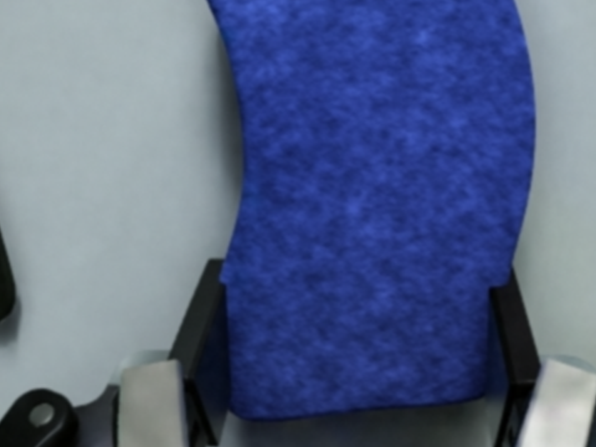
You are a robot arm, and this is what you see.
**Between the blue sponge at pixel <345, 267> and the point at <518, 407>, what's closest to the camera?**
point at <518, 407>

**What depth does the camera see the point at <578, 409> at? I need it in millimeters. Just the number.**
66

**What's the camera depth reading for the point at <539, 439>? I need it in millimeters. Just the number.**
63

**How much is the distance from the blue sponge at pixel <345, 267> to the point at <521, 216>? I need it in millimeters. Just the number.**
38

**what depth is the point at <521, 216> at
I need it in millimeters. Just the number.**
105

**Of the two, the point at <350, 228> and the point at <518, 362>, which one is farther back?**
point at <350, 228>

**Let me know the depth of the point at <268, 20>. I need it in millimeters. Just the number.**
111

